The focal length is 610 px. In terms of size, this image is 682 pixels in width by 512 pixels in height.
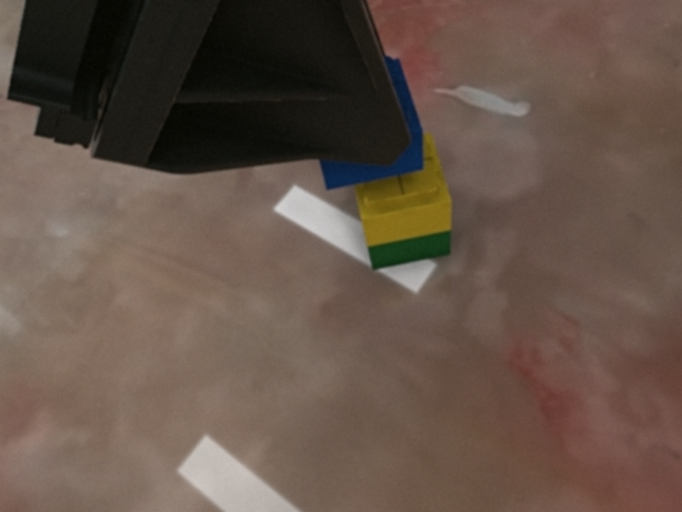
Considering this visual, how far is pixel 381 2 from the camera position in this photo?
0.32 m

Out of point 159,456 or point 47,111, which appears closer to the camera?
point 47,111

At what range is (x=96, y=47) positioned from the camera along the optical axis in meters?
0.13

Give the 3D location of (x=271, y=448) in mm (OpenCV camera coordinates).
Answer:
(-24, 66, 216)

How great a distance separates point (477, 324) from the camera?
8.88 inches

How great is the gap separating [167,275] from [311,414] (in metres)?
0.09

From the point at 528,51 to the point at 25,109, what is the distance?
254 millimetres

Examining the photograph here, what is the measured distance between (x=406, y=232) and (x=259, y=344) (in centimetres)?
7.0

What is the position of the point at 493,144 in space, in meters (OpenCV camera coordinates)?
(0.067, -0.049, 0.264)

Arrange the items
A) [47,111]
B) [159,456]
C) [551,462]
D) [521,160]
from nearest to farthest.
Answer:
[47,111] < [551,462] < [159,456] < [521,160]

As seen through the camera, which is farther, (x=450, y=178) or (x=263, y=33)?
(x=450, y=178)

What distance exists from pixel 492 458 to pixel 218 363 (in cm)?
10.4

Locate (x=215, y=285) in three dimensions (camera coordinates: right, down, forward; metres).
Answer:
(-0.050, 0.011, 0.251)

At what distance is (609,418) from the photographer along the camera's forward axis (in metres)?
0.20

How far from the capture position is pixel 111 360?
0.24 metres

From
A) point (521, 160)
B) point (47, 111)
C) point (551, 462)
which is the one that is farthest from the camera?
point (521, 160)

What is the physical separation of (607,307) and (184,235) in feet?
0.57

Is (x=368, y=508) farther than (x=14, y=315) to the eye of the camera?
No

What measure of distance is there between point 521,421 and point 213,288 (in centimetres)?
12.8

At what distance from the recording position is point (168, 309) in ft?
0.82

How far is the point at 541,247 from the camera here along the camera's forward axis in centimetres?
23.7

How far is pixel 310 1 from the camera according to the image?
0.415ft

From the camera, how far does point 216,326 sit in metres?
0.24
